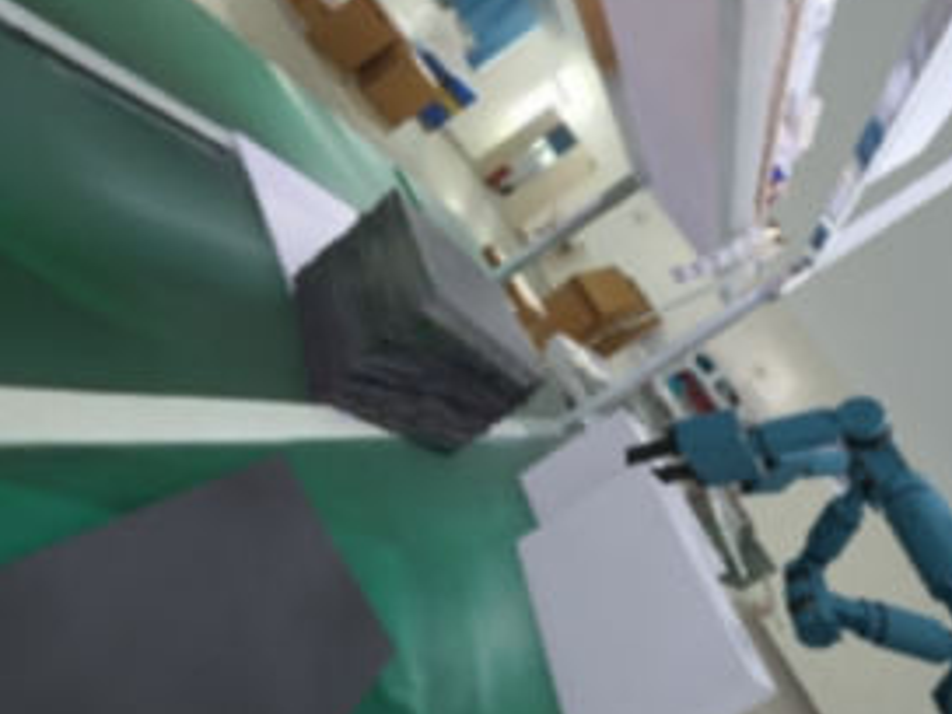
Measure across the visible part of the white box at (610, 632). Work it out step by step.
True span ~ 22.5 cm
Edge pixels: (549, 666), (714, 577)
Span in pixels = sqrt((714 - 549)**2 + (666 - 577)**2) = 187 px
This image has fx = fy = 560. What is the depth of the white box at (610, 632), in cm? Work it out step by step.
Depth = focal length * true span / span in pixels = 560 * 22.5 / 187 = 67.4 cm
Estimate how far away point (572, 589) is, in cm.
71.4
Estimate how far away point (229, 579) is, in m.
0.37
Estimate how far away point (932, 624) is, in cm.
110.5
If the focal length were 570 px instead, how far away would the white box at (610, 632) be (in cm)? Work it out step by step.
Depth = focal length * true span / span in pixels = 570 * 22.5 / 187 = 68.6 cm
